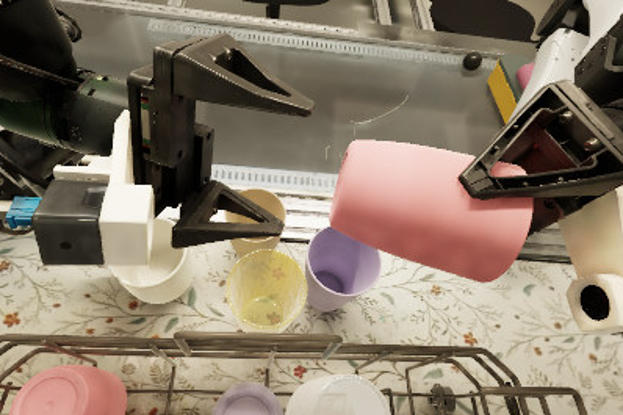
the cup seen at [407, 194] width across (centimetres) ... 7
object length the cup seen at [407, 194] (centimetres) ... 11
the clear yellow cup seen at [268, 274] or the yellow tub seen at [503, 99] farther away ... yellow tub
